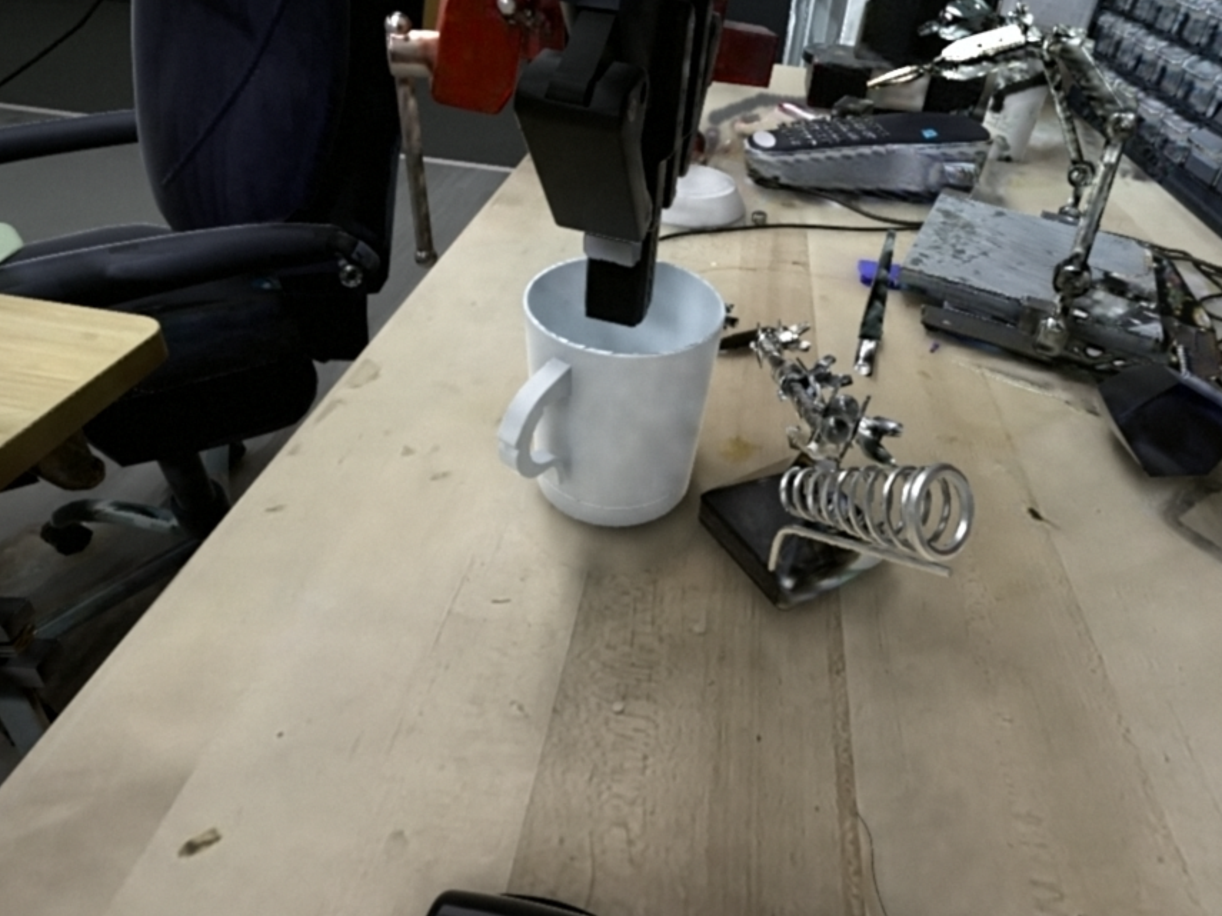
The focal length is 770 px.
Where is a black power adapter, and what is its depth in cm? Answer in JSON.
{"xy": [1179, 413], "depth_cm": 33.7}
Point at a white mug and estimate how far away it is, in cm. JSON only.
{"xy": [606, 465], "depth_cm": 28.0}
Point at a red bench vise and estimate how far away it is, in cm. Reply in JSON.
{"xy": [503, 27], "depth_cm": 56.6}
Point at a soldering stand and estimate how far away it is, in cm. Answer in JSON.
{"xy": [811, 518], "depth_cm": 24.9}
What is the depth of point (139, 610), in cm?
122.8
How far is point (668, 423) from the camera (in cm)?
27.5
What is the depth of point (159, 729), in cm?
22.1
